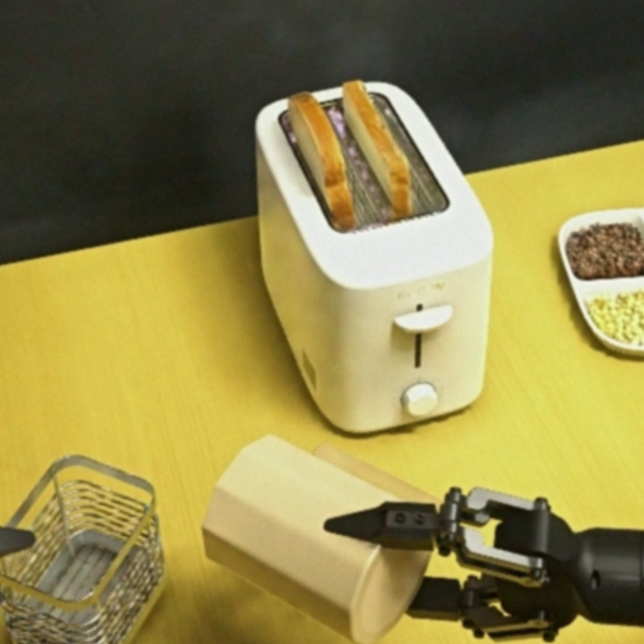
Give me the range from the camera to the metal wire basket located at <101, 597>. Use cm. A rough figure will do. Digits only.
88
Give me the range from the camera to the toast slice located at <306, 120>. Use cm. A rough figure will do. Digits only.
92
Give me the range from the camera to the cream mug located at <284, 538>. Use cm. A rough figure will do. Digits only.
69
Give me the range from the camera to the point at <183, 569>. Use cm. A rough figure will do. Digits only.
90
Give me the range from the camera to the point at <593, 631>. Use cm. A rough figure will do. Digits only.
87
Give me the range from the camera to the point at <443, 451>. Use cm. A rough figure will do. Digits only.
98
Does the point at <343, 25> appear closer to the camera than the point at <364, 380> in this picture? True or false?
false
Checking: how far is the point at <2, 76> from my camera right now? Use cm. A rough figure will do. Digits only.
110
